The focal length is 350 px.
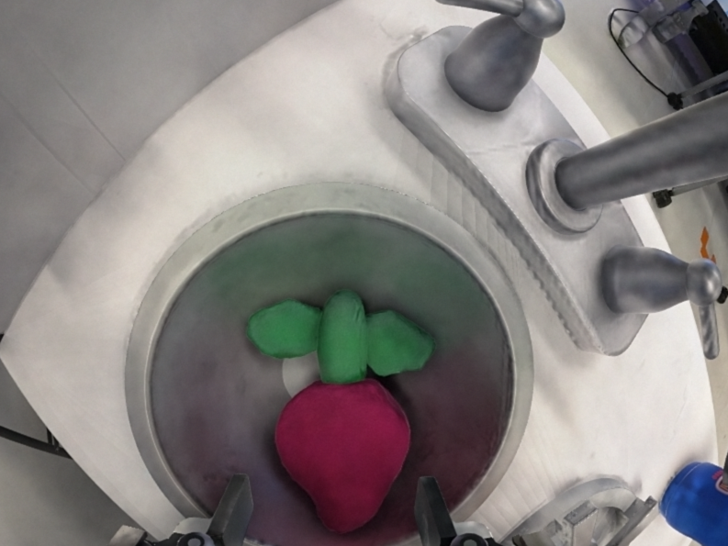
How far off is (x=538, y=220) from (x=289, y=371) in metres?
0.139

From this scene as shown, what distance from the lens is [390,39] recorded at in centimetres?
12.6

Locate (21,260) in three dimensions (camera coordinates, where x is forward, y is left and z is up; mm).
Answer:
(85, 130, 9)

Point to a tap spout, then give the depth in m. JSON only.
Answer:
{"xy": [640, 160], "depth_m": 0.071}

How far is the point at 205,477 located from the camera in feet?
0.394

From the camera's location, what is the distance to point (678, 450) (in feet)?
0.506

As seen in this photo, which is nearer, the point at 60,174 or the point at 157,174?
the point at 60,174

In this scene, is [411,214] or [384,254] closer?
[411,214]

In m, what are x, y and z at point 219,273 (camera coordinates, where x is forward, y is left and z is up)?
(0.126, 0.056, 0.001)

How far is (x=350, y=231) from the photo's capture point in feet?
0.448

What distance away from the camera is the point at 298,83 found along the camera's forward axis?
0.120 metres

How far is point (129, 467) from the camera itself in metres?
0.104

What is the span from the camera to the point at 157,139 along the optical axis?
11.1 centimetres

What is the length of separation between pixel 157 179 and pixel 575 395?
0.201 m

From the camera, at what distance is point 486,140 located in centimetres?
11.4

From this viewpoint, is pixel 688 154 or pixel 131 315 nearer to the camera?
pixel 688 154

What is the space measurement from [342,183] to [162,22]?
0.267 feet

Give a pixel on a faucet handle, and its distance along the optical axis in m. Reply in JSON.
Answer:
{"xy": [648, 272], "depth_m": 0.098}

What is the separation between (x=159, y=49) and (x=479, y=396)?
0.184 metres
